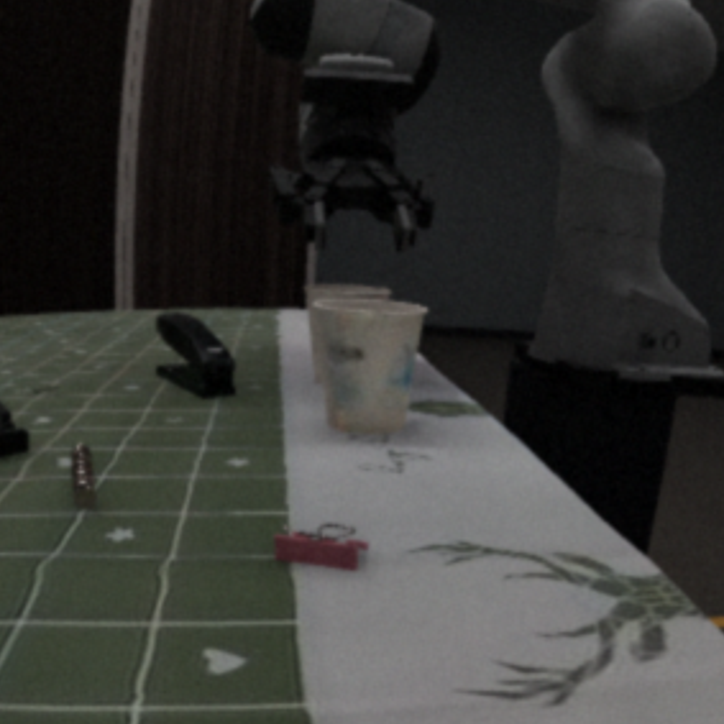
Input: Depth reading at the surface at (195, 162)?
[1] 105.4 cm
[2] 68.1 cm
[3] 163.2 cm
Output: 3
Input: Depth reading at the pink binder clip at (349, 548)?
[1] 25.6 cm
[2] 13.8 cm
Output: 1
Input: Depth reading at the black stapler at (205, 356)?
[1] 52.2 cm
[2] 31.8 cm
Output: 1
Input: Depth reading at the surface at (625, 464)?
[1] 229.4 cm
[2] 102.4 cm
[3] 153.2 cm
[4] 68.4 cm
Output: 4
